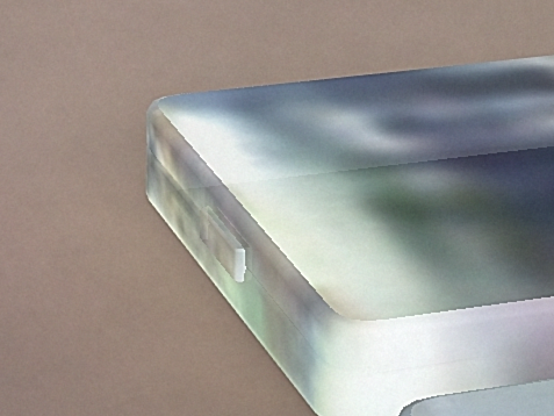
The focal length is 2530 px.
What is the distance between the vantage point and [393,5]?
1.386ft

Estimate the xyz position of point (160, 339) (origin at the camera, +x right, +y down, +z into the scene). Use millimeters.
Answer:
(-14, 16, 306)

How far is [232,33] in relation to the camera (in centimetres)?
40.8

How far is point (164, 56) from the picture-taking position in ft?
1.302

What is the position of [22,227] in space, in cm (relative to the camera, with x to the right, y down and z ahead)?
(-3.4, 0.3, 33.5)

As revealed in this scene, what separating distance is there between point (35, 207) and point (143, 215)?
0.049ft

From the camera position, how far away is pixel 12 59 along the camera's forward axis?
1.292 feet

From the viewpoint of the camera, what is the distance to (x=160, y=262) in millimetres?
326

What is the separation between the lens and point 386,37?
0.408 m

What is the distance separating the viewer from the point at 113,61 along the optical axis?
15.53 inches

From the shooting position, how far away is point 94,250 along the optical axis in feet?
1.080

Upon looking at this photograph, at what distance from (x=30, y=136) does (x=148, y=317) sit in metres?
0.062

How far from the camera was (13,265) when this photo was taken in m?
0.324

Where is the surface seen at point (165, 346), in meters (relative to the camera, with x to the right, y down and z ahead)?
(-0.013, 0.017, 0.304)
